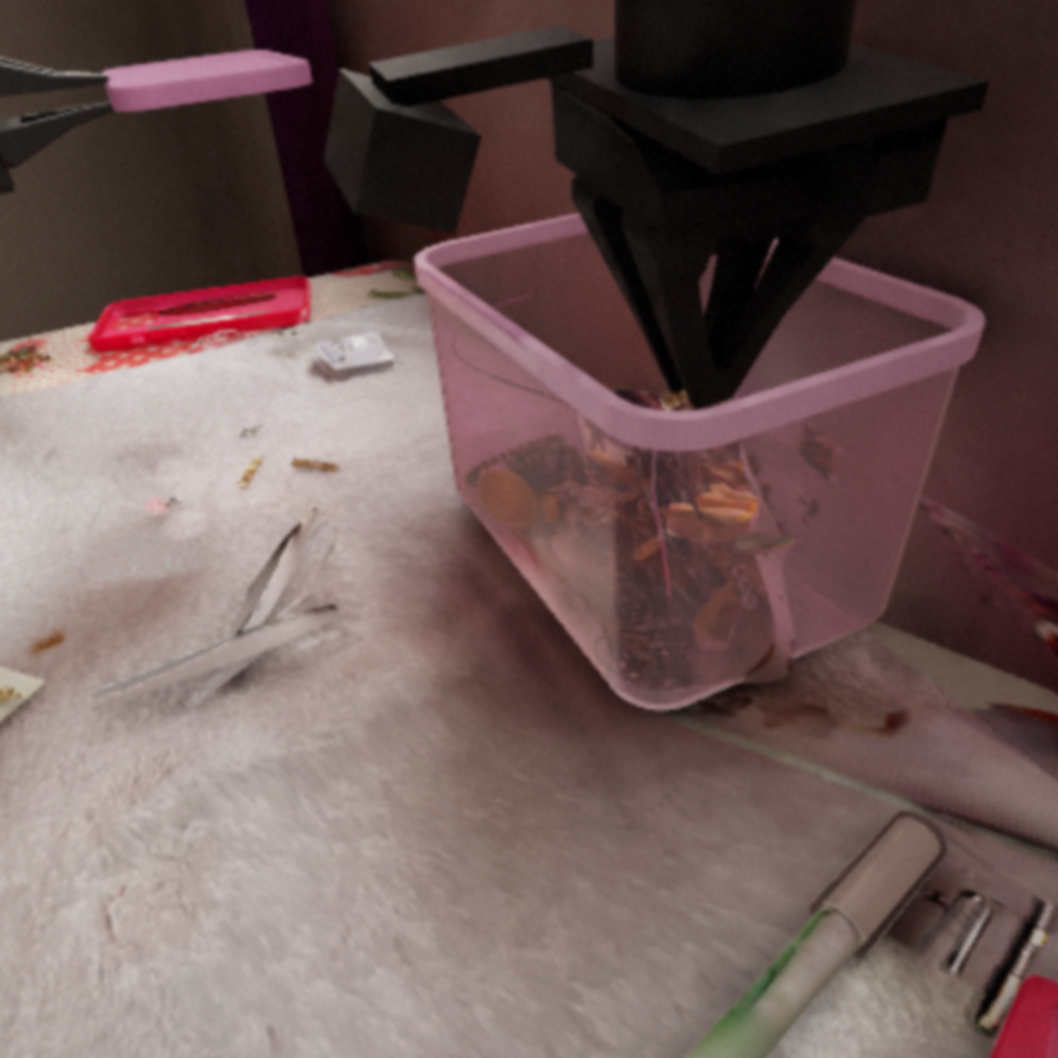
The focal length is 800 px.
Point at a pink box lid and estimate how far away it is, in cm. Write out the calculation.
Pixel: (252, 74)
Edge pixels: (107, 92), (308, 63)
Size in pixels = sqrt((308 - 107)^2 + (92 - 63)^2) = 203 px
Physical size ≈ 11.6 cm
Distance from the camera = focal length * physical size / size in pixels = 800 * 11.6 / 203 = 45.7 cm
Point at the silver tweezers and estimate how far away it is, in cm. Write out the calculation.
Pixel: (209, 653)
Edge pixels: (95, 697), (338, 611)
Size in pixels = sqrt((338 - 95)^2 + (697 - 611)^2) = 258 px
Physical size ≈ 8.3 cm
Distance from the camera = focal length * physical size / size in pixels = 800 * 8.3 / 258 = 25.7 cm
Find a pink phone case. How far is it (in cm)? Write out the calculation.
Pixel: (295, 292)
Edge pixels: (92, 329), (310, 299)
Size in pixels = sqrt((310 - 92)^2 + (329 - 299)^2) = 220 px
Physical size ≈ 15.6 cm
Distance from the camera = focal length * physical size / size in pixels = 800 * 15.6 / 220 = 56.7 cm
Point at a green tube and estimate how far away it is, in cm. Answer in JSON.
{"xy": [807, 959], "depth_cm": 17.5}
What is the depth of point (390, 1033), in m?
0.18
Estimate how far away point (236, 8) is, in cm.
113.0
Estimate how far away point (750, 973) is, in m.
0.18
